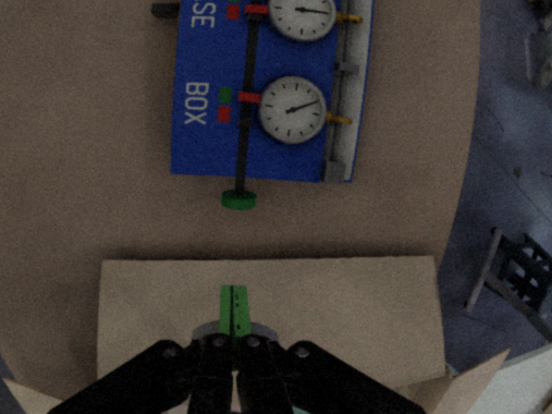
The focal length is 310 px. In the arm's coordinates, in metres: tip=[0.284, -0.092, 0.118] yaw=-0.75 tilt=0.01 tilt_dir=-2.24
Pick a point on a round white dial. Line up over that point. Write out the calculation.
Round white dial: at (294, 105)
Spot straight below the gripper: (229, 215)
Error right in the picture ~ 0.038 m
Error up in the picture ~ 0.100 m
Picture right, in the arm's axes = (cos(yaw), sin(yaw)) = (cos(-0.75), sin(-0.75)) = (0.732, -0.682)
Picture up, in the arm's axes = (-sin(yaw), cos(yaw)) = (0.682, 0.732)
Move = error right * picture right + error up * picture up = 0.038 * (0.732, -0.682) + 0.100 * (0.682, 0.732) = (0.096, 0.047) m
Goal = tip + move = (0.284, -0.092) + (0.096, 0.047) = (0.380, -0.045) m
Length of the move = sqrt(0.096**2 + 0.047**2) = 0.107 m
Lined up already (within 0.02 m)? 0.107 >= 0.02, so no
